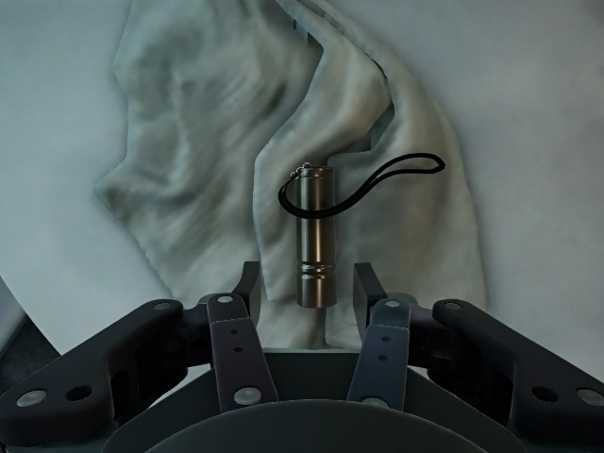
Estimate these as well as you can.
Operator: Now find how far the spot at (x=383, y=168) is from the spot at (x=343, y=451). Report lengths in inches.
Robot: Around 9.0 inches, point to point.
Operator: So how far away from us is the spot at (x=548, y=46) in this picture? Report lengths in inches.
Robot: I'd say 13.2 inches.
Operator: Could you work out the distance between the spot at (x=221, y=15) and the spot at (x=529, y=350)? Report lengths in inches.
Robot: Just about 11.5 inches.
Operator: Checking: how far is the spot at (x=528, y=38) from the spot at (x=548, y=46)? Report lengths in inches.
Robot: Straight line: 0.7 inches.
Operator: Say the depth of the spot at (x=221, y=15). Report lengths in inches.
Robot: Looks like 12.0 inches.
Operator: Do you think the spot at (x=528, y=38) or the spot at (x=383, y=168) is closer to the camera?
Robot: Looks like the spot at (x=383, y=168).
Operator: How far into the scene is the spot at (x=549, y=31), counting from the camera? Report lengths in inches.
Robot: I'd say 13.2 inches.
